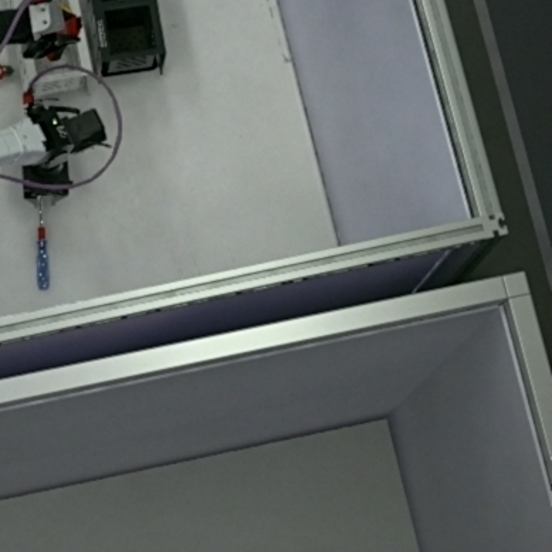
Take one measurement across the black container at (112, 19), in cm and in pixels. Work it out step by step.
Physical span ≈ 12.1 cm
Opposite edges: (89, 20), (158, 8)
Span in the image = √((158 − 89)² + (20 − 8)²) = 70 px
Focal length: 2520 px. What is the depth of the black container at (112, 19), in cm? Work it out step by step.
Distance from the camera = focal length × physical span ÷ span in the image = 2520 × 12.1 ÷ 70 = 435.6 cm
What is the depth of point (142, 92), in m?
4.29
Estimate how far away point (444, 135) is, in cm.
338.2
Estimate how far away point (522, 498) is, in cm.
334.2
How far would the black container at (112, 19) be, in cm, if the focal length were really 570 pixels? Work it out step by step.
Distance from the camera = focal length × physical span ÷ span in the image = 570 × 12.1 ÷ 70 = 98.5 cm
